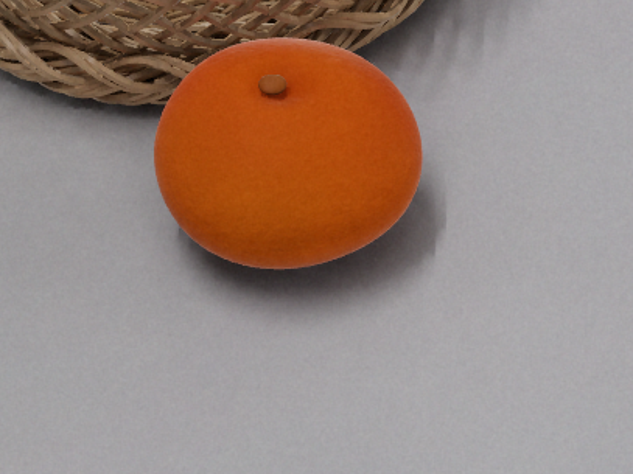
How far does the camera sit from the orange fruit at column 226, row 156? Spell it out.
Forty-six centimetres

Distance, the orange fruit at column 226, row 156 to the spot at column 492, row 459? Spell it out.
Eleven centimetres

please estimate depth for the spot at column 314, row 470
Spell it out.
Forty-five centimetres

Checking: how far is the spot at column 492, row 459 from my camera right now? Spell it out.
Forty-five centimetres

